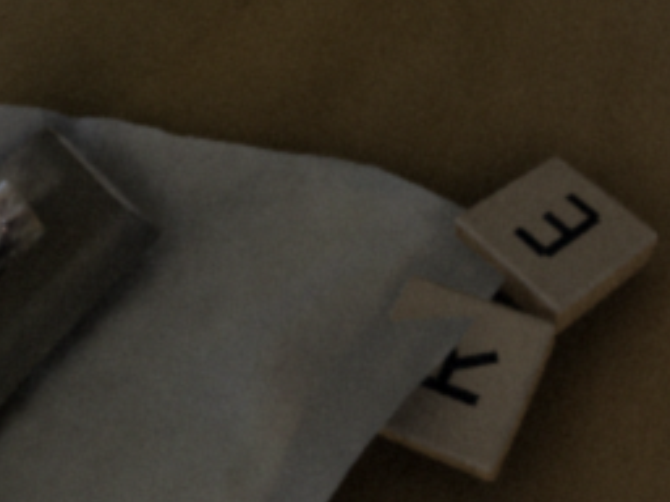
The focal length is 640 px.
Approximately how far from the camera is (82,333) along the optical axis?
98mm

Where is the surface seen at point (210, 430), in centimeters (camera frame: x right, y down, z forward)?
(-1.5, 2.1, 7.2)

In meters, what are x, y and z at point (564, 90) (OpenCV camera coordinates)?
(0.037, -0.027, 0.099)

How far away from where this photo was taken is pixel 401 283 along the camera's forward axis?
79mm

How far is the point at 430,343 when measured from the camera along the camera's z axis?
71 mm

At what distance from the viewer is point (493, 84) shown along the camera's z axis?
104 mm

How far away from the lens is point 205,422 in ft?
0.24

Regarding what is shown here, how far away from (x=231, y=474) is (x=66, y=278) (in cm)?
4.7

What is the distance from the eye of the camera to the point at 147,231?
0.10m

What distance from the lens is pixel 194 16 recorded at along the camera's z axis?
14.5 cm

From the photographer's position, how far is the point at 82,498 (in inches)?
2.94

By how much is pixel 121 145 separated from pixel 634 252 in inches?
3.70

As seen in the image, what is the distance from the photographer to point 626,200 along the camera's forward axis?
84mm

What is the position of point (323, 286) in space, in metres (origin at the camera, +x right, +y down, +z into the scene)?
(-0.002, 0.005, 0.082)
